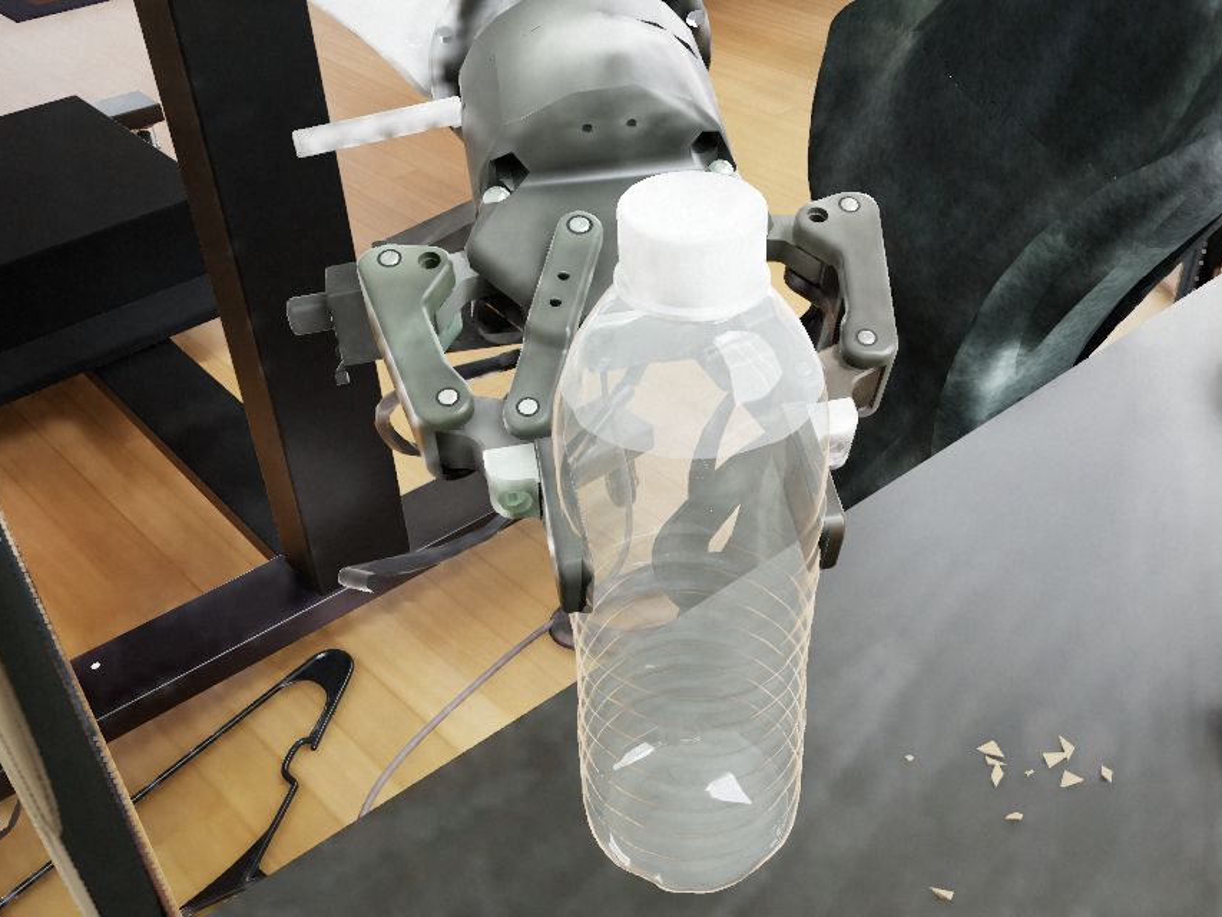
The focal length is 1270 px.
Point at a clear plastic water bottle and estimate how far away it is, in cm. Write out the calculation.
Position in the image: (699, 616)
Opposite edges: (587, 587), (814, 589)
Apparent size = √((814 - 587)² + (589 - 587)²) = 227 px
Physical size ≈ 5.3 cm
Distance from the camera = focal length × physical size / apparent size = 1270 × 5.3 / 227 = 29.7 cm
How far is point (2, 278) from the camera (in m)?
1.270
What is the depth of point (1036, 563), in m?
0.535
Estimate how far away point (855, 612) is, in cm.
51.2
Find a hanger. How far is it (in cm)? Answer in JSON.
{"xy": [337, 672], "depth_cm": 109.5}
